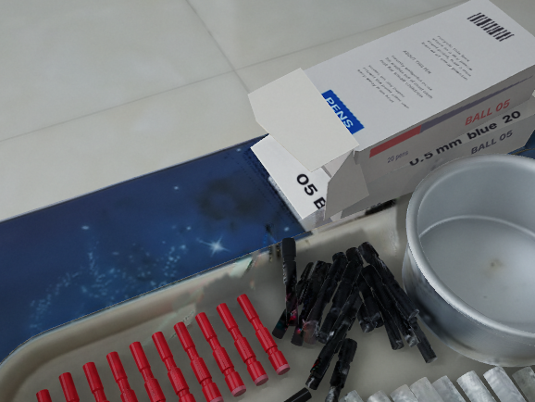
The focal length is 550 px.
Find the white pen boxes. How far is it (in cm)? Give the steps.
Location: (431, 73)
Opposite edges: (265, 168), (521, 26)
Apparent size = √((521 - 265)² + (168 - 26)²) = 293 px
True size ≈ 17.6 cm
Distance from the camera = focal length · true size / apparent size = 550 · 17.6 / 293 = 33.0 cm
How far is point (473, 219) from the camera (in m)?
0.330
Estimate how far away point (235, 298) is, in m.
0.302
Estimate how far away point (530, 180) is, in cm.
29.9
